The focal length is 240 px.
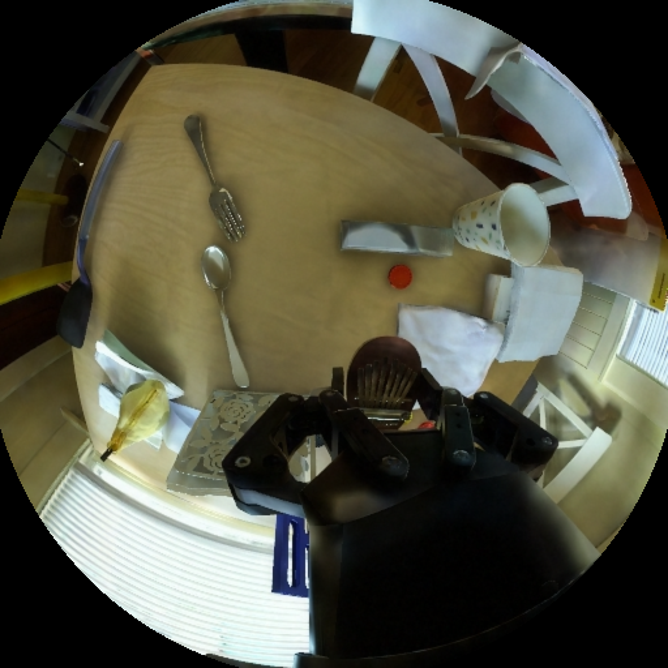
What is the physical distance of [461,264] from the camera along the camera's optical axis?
28.9 cm

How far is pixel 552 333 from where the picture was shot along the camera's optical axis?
283 mm

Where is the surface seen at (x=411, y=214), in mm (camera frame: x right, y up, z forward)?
(97, 149, 263)

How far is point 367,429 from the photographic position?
8.4 centimetres

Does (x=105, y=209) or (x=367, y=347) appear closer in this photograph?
(x=367, y=347)

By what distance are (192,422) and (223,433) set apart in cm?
12.9

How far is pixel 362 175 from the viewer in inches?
9.53

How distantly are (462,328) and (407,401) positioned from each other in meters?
0.21

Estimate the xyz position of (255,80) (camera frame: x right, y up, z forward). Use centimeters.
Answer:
(-10.5, 33.8, 17.5)

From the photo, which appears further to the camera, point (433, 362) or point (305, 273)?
point (433, 362)

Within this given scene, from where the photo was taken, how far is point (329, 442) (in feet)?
0.37

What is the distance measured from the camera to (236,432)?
255mm

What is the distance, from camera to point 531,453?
0.07m

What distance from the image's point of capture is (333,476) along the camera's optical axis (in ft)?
0.23

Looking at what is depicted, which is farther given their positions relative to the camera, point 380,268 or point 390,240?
point 380,268

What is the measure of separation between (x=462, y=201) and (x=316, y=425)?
0.32 meters

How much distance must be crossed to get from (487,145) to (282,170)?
12.64 inches
